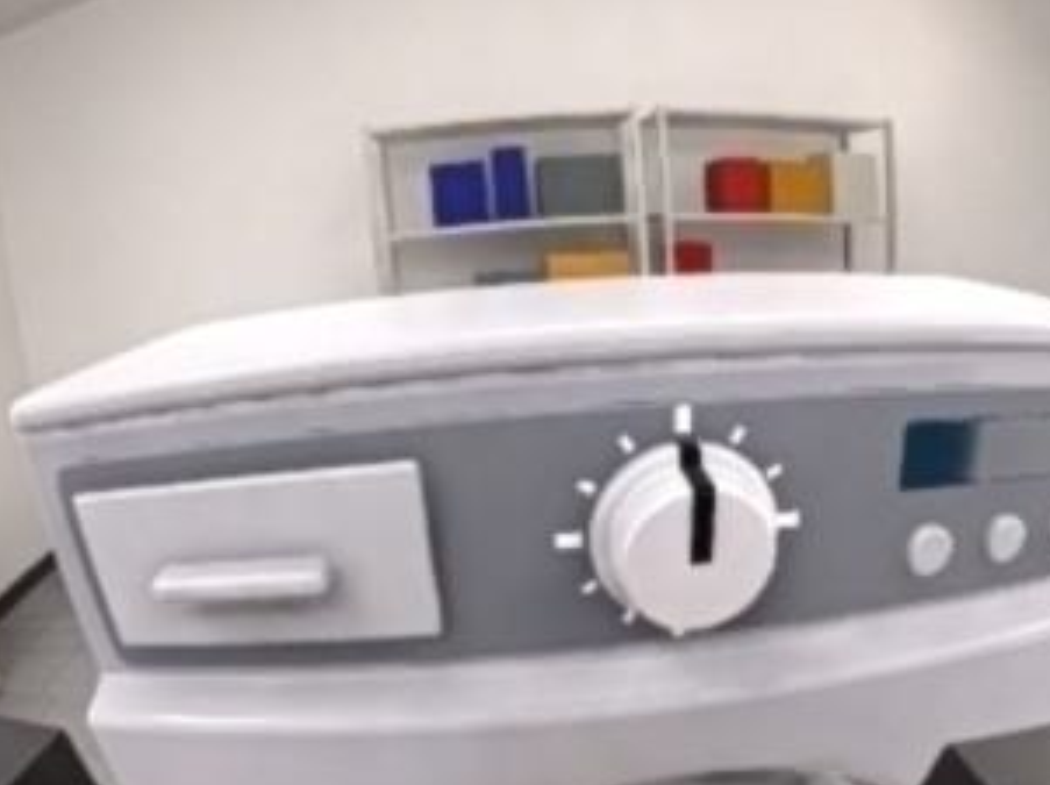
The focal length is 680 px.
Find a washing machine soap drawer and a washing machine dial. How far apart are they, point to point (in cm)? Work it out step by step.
Washing machine soap drawer: pixel (329, 573), depth ≈ 16.1 cm
Washing machine dial: pixel (657, 542), depth ≈ 14.8 cm
Offset in the image plane ≈ 7.8 cm
Depth offset = 16.1 − 14.8 = 1.3 cm
Total distance = √(offset in the image plane² + depth offset²) = √(7.8² + 1.3²) = 7.9 cm
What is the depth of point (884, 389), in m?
0.156
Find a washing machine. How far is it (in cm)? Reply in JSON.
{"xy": [995, 549], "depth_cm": 16.9}
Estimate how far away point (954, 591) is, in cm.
17.9
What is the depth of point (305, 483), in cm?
15.6
